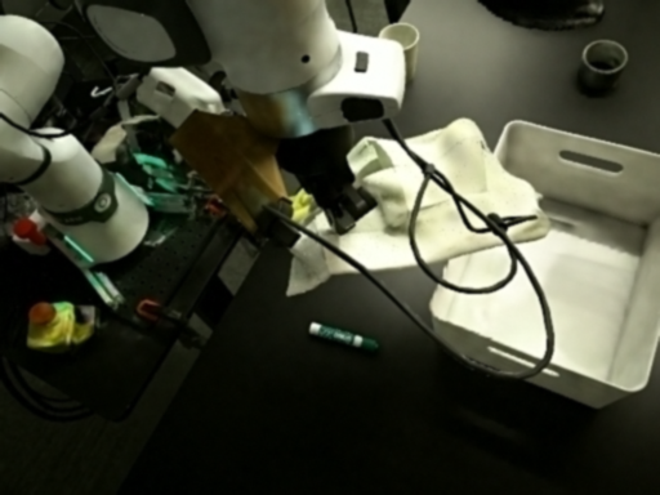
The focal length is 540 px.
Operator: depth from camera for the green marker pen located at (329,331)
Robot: Approximately 92.6 centimeters.
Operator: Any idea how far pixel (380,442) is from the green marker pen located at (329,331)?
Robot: Approximately 19.8 centimeters.
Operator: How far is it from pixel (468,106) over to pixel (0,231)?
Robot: Approximately 96.4 centimeters.
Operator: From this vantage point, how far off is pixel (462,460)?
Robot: Approximately 81.8 centimeters.
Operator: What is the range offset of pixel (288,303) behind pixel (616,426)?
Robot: Approximately 17.1 centimeters.
